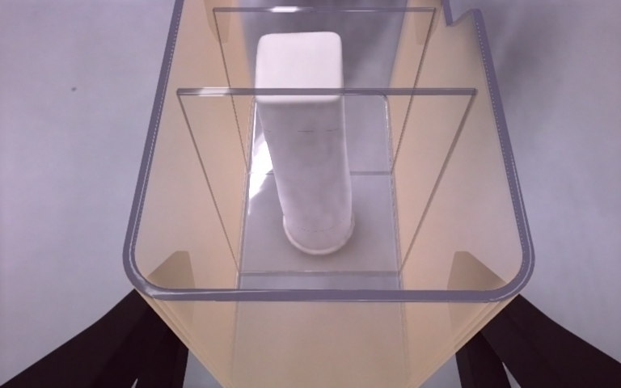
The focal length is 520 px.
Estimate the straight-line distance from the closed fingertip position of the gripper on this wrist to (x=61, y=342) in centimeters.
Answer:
10.2

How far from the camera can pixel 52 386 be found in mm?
72

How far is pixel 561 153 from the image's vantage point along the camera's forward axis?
206mm

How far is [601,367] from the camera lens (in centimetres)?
7.6

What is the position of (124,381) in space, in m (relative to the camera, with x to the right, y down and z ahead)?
(-0.030, 0.030, 0.084)

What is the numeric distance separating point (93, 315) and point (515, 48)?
20.3cm

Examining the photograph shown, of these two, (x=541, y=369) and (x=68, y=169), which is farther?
(x=68, y=169)

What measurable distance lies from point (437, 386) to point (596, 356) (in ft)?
0.304

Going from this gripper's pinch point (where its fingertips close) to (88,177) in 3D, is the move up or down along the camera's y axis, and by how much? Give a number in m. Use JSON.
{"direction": "up", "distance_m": 0.025}

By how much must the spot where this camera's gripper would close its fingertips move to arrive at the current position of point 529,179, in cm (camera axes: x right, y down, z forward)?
(8.1, -2.4, 7.4)

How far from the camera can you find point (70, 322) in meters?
0.176

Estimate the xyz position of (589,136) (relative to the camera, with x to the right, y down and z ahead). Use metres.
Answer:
(0.111, -0.023, 0.209)

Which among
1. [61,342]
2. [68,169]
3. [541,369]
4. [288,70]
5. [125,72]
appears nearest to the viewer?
[541,369]

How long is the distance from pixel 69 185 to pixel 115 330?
0.133 metres

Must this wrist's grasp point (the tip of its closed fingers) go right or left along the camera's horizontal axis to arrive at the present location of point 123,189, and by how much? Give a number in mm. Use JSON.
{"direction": "left", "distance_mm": 74}

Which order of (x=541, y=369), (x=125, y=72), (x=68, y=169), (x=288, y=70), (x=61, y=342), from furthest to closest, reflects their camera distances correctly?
1. (x=125, y=72)
2. (x=68, y=169)
3. (x=61, y=342)
4. (x=288, y=70)
5. (x=541, y=369)

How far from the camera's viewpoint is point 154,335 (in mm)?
97

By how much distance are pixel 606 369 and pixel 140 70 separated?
210mm

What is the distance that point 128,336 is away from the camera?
85mm

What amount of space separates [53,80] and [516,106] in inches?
7.78

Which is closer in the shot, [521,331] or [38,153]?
[521,331]

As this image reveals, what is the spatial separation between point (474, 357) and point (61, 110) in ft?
0.624

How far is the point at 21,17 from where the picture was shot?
0.812ft

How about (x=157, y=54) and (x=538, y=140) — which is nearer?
(x=538, y=140)

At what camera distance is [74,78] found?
0.229 metres

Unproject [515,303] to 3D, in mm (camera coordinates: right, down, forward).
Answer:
(37, 20, 95)

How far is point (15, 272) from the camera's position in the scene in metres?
0.185
